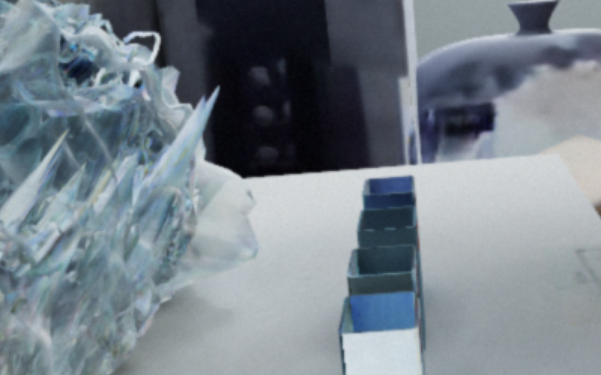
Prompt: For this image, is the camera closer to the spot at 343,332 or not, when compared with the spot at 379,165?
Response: yes

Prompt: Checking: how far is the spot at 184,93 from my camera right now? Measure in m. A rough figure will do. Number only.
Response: 1.5

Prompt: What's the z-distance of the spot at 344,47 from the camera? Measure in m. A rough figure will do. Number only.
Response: 1.4

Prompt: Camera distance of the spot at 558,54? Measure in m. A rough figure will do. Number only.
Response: 1.6

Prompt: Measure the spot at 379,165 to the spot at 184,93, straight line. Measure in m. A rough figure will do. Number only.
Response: 0.3

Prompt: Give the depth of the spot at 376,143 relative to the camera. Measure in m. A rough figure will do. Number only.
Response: 1.5

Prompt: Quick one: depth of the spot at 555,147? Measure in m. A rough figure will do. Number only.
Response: 1.3

